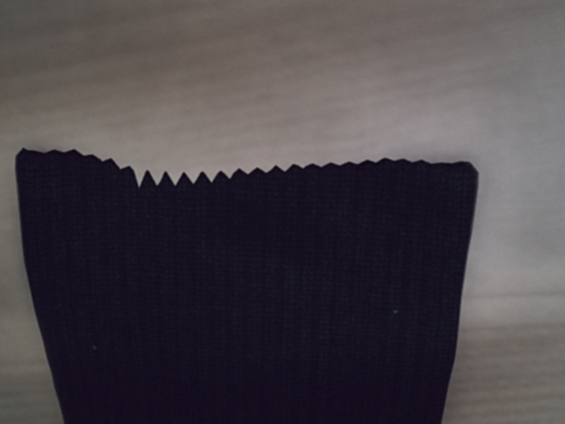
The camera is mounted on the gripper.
The spot at (x=404, y=160) appears at a camera distance of 10.2 cm.
The Euclidean distance from the black sock at (x=119, y=265) to the spot at (x=317, y=372) measures 4.0 cm.
The camera sees the black sock at (x=119, y=265) at a depth of 10.9 cm.
The spot at (x=336, y=195) lies at roughly 10.4 cm from the camera.
From the lens, the spot at (x=28, y=212) is about 10.2 cm away.
The segment joining the spot at (x=22, y=94) and the spot at (x=19, y=254) has a length of 2.9 cm.
